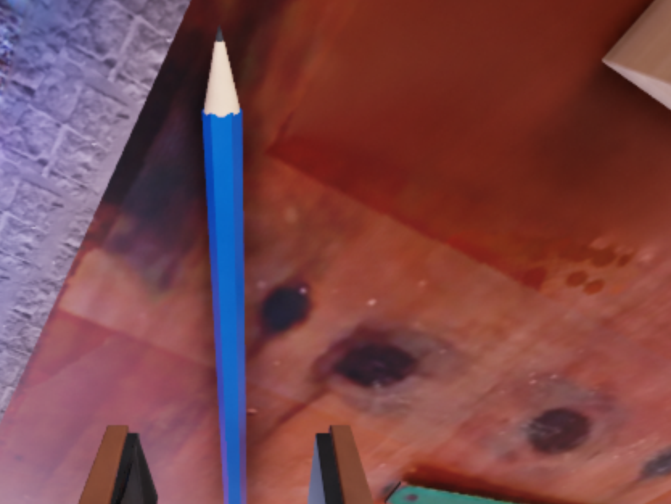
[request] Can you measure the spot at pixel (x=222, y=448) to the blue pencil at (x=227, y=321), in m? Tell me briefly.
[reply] About 0.052 metres apart.
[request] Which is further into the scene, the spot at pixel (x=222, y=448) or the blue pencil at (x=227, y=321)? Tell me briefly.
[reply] Looks like the spot at pixel (x=222, y=448).
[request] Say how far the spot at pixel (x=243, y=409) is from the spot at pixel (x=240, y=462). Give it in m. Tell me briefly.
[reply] That's roughly 0.022 metres.
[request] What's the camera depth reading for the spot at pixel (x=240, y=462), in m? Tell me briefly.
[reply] The spot at pixel (x=240, y=462) sits about 0.144 metres away.
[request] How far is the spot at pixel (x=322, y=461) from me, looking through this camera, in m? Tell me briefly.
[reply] It's 0.096 metres away.
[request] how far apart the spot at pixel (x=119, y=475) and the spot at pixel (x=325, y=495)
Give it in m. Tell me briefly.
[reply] 0.039 metres
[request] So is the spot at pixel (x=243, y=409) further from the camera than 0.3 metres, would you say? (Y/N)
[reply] N.
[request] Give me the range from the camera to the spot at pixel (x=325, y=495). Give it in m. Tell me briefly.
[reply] Looks like 0.090 metres.
